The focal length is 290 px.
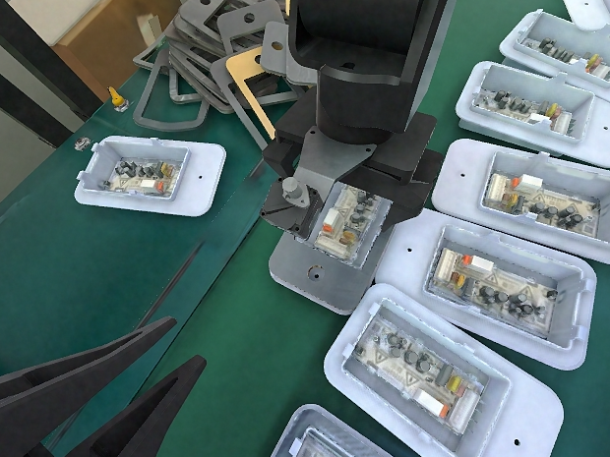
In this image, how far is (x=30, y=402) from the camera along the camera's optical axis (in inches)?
3.93

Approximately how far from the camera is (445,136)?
36.8 centimetres

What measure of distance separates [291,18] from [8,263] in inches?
17.82

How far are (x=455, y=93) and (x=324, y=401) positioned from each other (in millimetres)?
411

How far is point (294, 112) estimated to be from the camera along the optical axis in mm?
215

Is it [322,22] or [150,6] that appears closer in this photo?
[322,22]

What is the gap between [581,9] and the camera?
375mm

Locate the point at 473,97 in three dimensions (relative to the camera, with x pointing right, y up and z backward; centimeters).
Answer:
(20.3, 15.7, -34.7)

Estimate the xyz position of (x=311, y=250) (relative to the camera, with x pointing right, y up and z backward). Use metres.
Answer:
(0.006, -0.022, -0.288)

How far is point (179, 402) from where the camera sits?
0.139 m

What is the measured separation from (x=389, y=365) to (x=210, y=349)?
17.9 cm

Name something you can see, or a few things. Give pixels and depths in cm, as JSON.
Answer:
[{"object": "gasket", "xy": [204, 107], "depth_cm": 40.9}, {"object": "white housing", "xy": [511, 307], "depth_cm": 27.2}]

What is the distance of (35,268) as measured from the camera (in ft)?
1.173

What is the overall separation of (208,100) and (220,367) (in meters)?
0.350

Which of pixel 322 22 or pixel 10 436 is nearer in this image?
pixel 10 436

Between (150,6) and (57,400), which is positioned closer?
(57,400)

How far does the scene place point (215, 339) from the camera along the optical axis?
11.93 inches

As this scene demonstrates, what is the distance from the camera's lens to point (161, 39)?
506 millimetres
